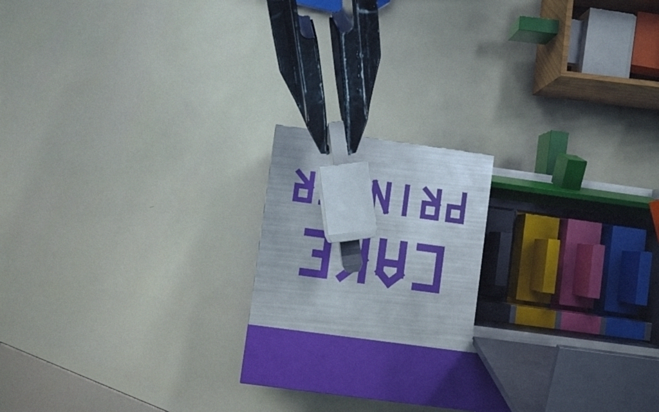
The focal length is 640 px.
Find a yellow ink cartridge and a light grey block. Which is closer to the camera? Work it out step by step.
Yellow ink cartridge: at (529, 258), depth ≈ 32.8 cm
Light grey block: at (345, 228), depth ≈ 23.4 cm
Depths: 23.4 < 32.8
Answer: light grey block
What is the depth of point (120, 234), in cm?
37.3
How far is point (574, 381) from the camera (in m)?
0.209
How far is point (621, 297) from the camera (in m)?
0.325
